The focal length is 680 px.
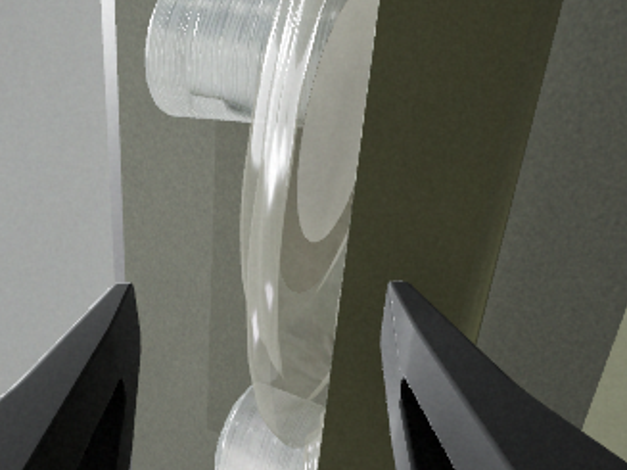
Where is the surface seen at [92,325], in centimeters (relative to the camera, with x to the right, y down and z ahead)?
(-3.0, 1.2, 8.9)

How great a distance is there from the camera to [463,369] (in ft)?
0.27

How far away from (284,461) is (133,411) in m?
0.80

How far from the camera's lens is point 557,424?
72mm

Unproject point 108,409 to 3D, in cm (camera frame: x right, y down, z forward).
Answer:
(-3.0, 2.5, 9.8)

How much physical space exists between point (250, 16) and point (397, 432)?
21.84 inches

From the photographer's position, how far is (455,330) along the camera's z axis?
0.09m

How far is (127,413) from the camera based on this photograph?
3.97 inches

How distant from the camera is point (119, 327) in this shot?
0.10 m

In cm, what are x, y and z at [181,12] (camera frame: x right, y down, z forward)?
(-12.8, -21.4, 62.9)

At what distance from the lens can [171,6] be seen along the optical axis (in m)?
0.63

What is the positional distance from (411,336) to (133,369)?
0.142ft

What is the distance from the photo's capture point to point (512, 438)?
0.07 metres

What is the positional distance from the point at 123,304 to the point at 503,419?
0.05 m

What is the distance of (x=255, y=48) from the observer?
0.60 m

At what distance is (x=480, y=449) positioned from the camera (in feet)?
0.23

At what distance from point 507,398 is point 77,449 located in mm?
47
